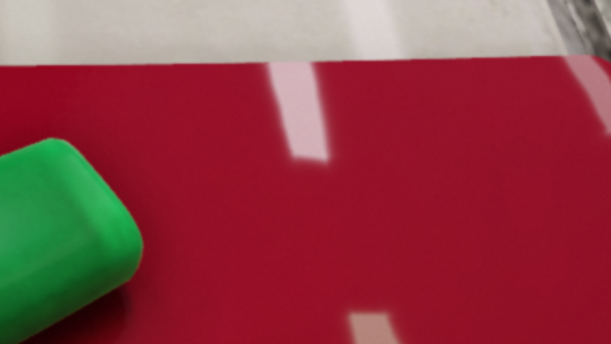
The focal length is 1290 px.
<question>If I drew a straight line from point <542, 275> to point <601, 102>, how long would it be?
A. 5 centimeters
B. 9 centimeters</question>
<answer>A.</answer>
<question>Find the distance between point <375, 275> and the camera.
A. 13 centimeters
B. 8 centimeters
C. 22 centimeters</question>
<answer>C.</answer>
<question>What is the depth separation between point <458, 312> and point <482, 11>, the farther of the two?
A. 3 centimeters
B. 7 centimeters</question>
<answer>B.</answer>
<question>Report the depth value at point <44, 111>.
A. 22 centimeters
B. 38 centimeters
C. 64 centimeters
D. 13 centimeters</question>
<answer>A.</answer>
